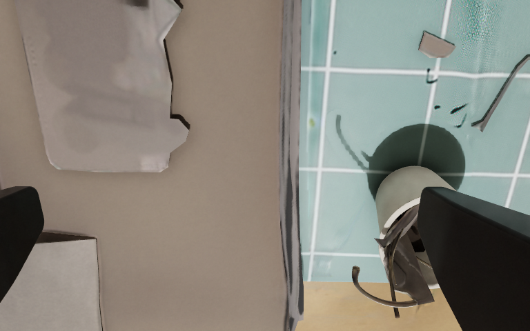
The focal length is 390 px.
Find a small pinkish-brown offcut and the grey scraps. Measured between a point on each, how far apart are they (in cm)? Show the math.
Small pinkish-brown offcut: at (432, 48), depth ≈ 19.6 cm
Grey scraps: at (399, 271), depth ≈ 19.3 cm
Offset across the image ≈ 11.1 cm
Depth offset = 19.6 - 19.3 = 0.3 cm
Straight-line distance = √(offset across the image² + depth offset²) = √(11.1² + 0.3²) = 11.1 cm
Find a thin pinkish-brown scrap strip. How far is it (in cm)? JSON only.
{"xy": [482, 127], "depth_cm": 21.1}
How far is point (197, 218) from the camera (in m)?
0.21
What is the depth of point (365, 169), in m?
0.22
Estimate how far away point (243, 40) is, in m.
0.17
